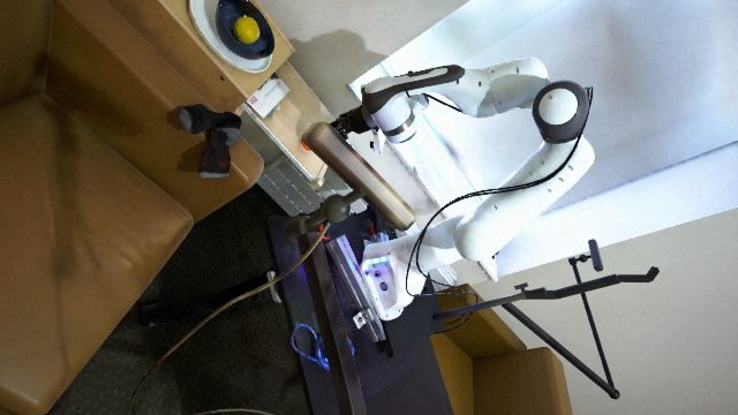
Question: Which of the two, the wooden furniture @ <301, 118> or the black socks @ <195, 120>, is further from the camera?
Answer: the wooden furniture

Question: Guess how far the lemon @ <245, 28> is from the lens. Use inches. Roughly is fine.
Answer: approximately 42 inches

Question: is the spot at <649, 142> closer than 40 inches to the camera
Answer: no

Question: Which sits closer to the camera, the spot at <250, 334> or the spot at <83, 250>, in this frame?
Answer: the spot at <83, 250>

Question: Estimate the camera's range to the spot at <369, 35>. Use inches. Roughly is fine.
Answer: approximately 54 inches

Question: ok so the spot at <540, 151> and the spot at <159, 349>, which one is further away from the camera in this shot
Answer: the spot at <159, 349>

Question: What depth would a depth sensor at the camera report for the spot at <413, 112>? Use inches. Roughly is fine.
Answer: approximately 40 inches

